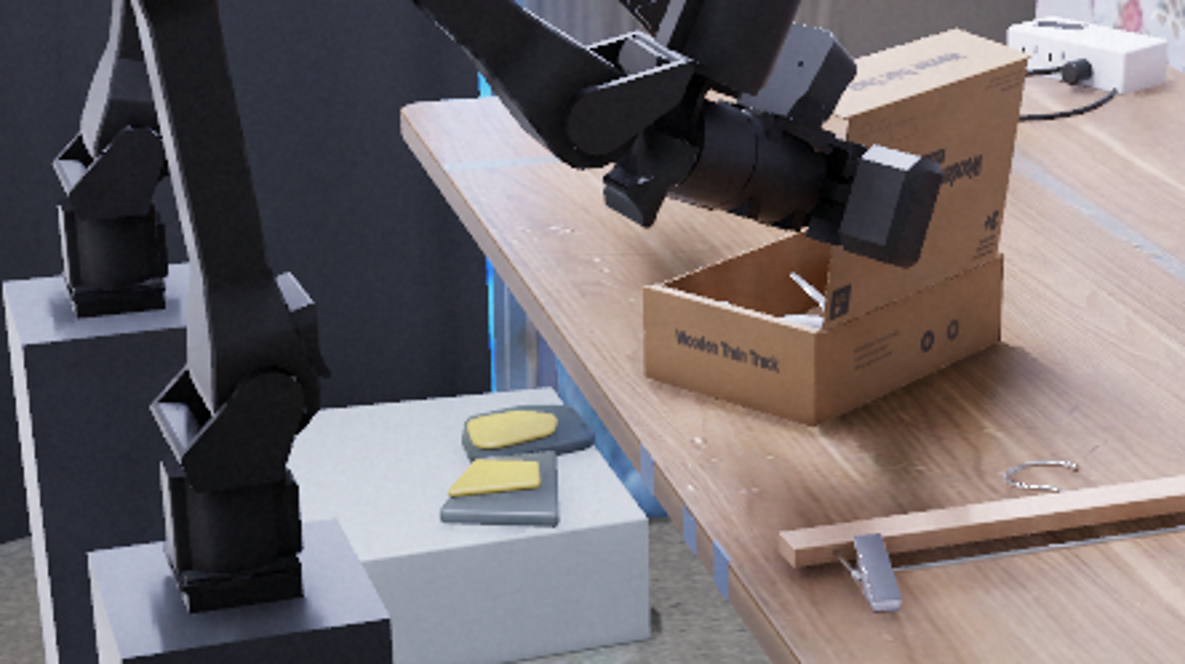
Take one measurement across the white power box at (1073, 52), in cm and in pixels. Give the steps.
Actual span ≈ 15.1 cm
Opposite edges: (1009, 39), (1165, 72)
Apparent span = sqrt((1165 - 1009)^2 + (72 - 39)^2) = 159 px
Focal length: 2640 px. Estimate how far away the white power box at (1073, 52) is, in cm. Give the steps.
Distance = focal length * actual span / apparent span = 2640 * 15.1 / 159 = 250.7 cm
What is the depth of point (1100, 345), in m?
1.786
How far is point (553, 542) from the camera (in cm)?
318.6
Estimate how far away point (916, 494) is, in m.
1.547
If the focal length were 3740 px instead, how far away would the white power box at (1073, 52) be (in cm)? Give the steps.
Distance = focal length * actual span / apparent span = 3740 * 15.1 / 159 = 355.2 cm
